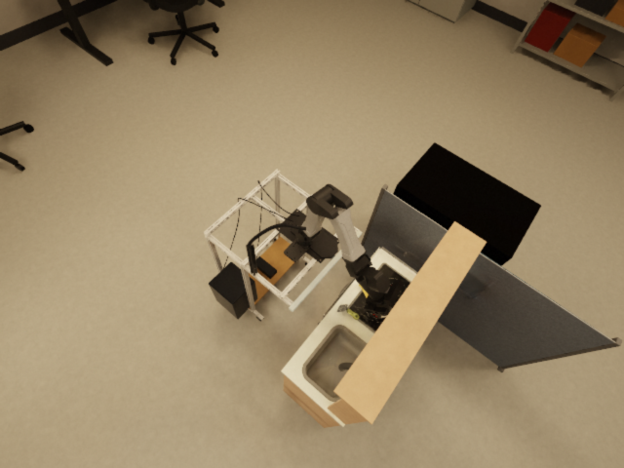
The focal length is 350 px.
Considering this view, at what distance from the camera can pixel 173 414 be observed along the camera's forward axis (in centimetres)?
176.8

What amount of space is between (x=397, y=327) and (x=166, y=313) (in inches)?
59.81

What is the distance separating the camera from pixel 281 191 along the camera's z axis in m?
2.492

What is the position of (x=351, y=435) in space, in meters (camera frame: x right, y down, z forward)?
(0.199, 1.016, 1.784)

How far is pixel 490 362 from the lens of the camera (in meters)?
2.017

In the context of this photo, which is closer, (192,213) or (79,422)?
(79,422)

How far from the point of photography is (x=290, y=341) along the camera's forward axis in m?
1.988

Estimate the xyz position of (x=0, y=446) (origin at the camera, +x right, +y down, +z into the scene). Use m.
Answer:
(-1.455, 0.991, 1.652)

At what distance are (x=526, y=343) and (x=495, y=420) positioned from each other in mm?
525

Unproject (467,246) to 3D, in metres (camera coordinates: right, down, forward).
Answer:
(0.475, 0.037, 1.081)

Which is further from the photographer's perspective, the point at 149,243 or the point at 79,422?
the point at 149,243

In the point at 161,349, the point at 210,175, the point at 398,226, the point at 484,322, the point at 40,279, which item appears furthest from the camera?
the point at 210,175

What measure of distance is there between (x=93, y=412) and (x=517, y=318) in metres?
2.058

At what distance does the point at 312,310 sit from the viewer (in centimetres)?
208.6

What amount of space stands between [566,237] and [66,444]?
3.215 meters

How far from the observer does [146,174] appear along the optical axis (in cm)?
247.7

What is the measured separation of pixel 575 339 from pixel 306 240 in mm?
1137

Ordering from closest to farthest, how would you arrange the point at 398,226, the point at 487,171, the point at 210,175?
the point at 398,226
the point at 210,175
the point at 487,171

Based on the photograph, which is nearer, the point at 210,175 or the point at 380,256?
the point at 380,256

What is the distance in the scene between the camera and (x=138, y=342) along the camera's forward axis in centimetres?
192.3

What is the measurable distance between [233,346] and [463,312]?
124.2 centimetres

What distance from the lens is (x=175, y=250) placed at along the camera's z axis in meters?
2.209

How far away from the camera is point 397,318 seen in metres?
0.952
